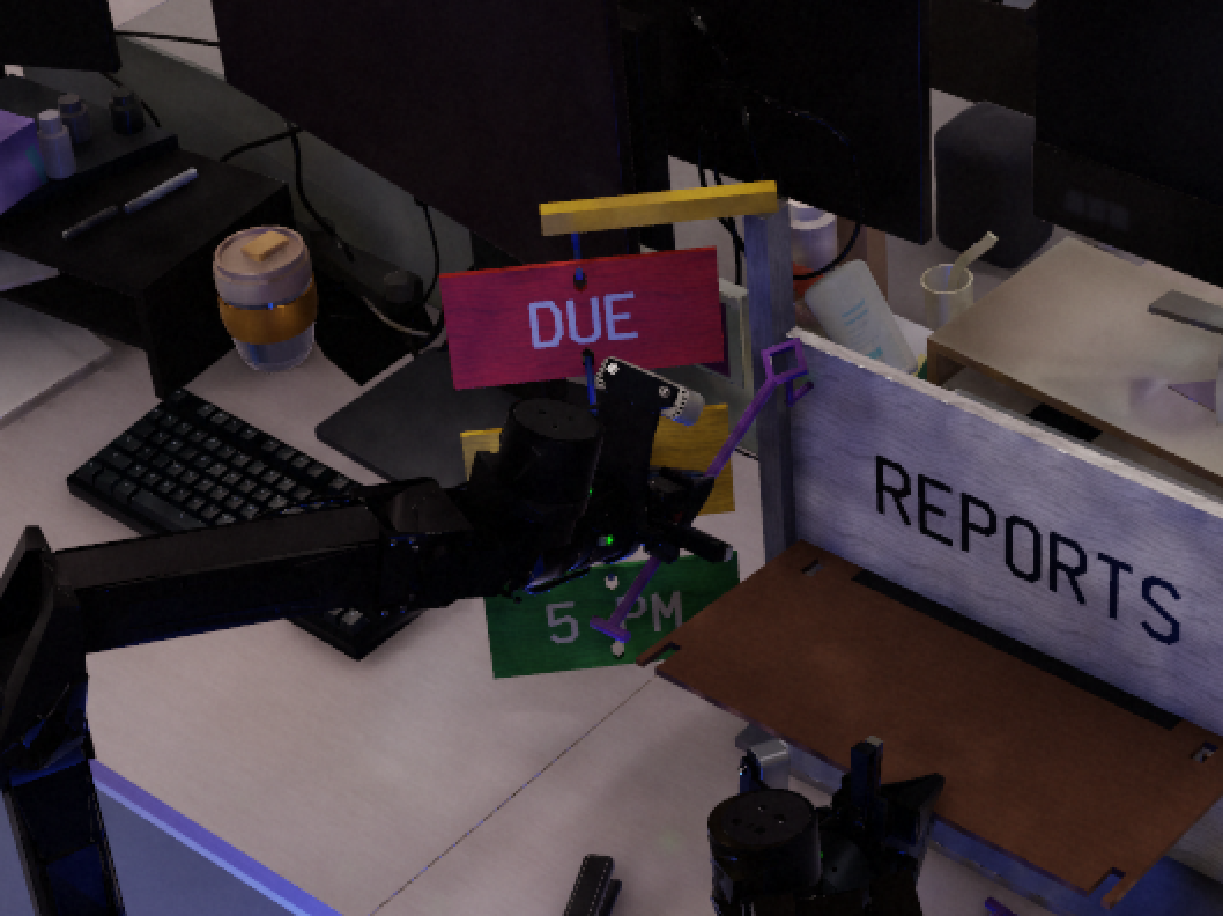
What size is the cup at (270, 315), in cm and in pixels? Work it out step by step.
Real size ~ 13.2 cm
Endpoints: (253, 227), (282, 370)
Size in the image = sqrt((282 - 253)**2 + (370 - 227)**2) = 146 px
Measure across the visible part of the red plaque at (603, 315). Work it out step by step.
Real size ~ 19.2 cm
Endpoints: (446, 332), (720, 303)
Size in the image = sqrt((720 - 446)**2 + (332 - 303)**2) = 276 px
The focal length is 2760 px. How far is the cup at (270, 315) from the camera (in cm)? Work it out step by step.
Depth = focal length * real size / size in the image = 2760 * 13.2 / 146 = 249.5 cm
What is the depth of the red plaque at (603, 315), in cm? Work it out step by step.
Depth = focal length * real size / size in the image = 2760 * 19.2 / 276 = 192.0 cm
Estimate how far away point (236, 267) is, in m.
2.46
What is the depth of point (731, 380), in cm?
235.8
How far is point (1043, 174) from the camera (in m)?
2.27
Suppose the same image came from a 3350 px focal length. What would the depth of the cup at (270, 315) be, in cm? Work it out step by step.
Depth = focal length * real size / size in the image = 3350 * 13.2 / 146 = 302.9 cm
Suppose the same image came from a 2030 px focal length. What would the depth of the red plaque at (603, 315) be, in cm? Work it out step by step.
Depth = focal length * real size / size in the image = 2030 * 19.2 / 276 = 141.2 cm
